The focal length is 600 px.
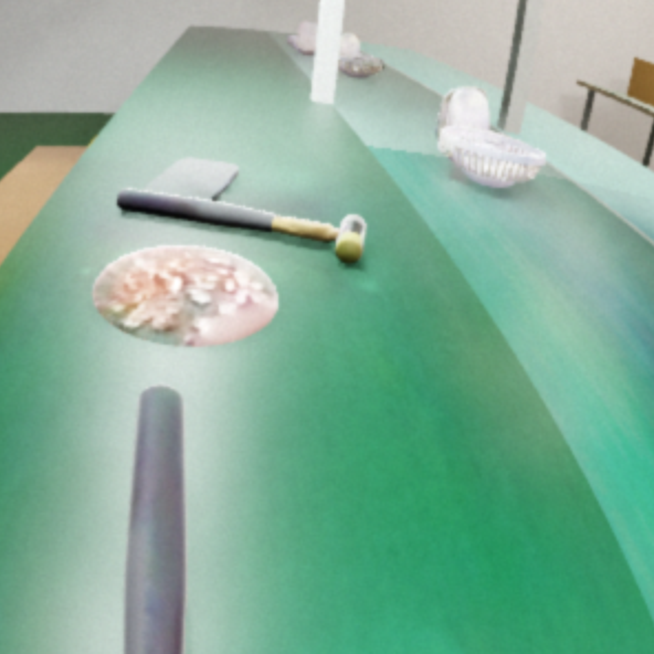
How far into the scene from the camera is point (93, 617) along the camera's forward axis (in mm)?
201

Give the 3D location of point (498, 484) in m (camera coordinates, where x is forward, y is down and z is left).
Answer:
(0.312, 0.082, -0.095)

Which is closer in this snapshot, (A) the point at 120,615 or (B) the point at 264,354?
(A) the point at 120,615

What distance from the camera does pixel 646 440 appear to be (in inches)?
14.71

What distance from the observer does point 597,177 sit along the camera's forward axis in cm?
103.8

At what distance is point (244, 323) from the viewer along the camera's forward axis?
39.0 centimetres

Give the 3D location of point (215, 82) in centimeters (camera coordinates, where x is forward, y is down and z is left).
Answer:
(121.9, -52.9, 22.1)

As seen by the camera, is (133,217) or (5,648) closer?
(5,648)

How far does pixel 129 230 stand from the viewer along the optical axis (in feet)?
1.64

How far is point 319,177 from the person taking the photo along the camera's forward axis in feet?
2.32

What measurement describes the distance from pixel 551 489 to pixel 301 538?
0.487 feet

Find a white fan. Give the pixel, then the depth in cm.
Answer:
[465, 124], 86.8 cm

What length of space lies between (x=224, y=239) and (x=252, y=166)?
22.8cm

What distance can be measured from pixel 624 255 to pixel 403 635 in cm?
61.1

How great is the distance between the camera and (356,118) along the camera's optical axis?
3.514 ft

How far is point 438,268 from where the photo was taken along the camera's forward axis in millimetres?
536

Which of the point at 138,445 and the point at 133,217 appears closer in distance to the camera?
the point at 138,445

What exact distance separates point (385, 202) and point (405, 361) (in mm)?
315
